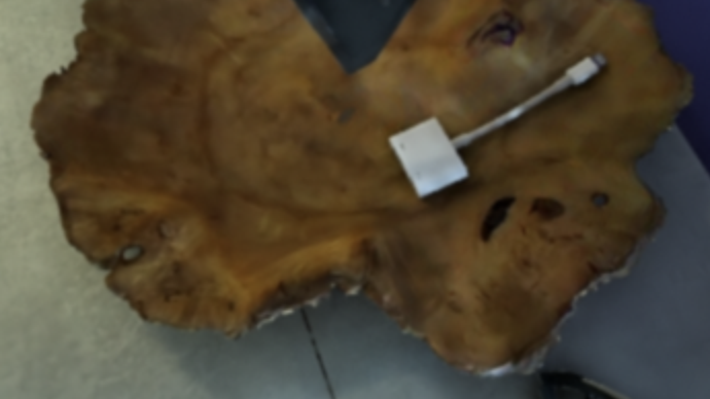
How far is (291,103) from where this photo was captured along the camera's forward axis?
39.0cm

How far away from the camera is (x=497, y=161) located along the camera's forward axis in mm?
367

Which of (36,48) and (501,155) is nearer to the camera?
(501,155)

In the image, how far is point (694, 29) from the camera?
1.319ft

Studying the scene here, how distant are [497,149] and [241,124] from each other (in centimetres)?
13.5

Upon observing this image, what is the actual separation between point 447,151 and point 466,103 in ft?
0.107

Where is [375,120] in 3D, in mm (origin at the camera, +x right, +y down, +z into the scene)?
(11, -43, 387)

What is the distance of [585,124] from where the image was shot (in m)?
0.365

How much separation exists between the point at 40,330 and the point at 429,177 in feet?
0.698

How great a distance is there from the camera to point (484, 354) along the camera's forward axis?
29.9cm

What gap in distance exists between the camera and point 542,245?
327 mm

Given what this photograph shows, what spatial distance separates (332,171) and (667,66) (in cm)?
17.0

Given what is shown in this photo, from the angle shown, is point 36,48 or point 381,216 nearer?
point 381,216

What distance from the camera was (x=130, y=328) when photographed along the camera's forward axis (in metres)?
0.351

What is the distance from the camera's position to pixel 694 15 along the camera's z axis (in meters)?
0.398

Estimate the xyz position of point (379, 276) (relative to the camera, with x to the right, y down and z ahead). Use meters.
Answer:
(0.010, 0.034, 0.312)

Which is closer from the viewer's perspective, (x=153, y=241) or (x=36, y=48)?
(x=153, y=241)
